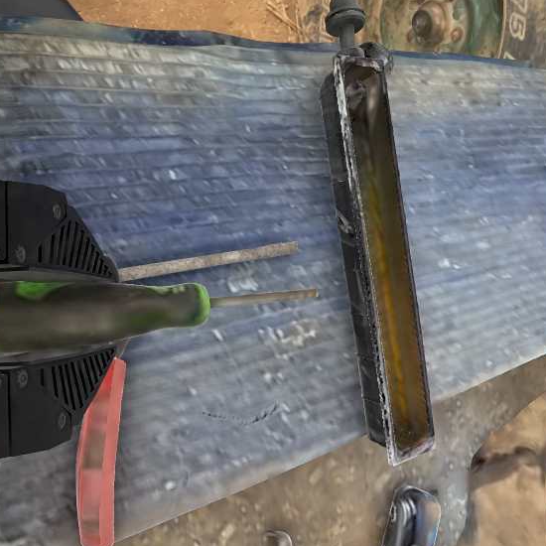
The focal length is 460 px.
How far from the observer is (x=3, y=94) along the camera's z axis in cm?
25.6

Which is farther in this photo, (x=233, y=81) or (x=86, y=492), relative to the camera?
(x=233, y=81)

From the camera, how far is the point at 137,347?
0.276m

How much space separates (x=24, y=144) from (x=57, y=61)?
5.5cm

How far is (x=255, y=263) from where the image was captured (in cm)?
31.8

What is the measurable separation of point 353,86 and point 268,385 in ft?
0.785

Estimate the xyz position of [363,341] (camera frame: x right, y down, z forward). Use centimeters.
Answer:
(6.4, 4.8, 32.1)

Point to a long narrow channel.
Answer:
[375, 215]

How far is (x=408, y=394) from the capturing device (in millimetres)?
335

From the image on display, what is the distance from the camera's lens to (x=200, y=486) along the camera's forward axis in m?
0.283

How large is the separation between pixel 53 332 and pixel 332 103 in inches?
9.12

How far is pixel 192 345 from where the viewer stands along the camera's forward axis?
0.959ft

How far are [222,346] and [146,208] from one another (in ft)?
0.331

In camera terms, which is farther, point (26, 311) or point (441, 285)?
point (441, 285)

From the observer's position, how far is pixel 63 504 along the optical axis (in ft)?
0.816

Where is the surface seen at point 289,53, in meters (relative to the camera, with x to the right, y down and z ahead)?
(0.013, -0.168, 0.352)

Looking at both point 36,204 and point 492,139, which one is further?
point 492,139

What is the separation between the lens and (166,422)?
10.97 inches
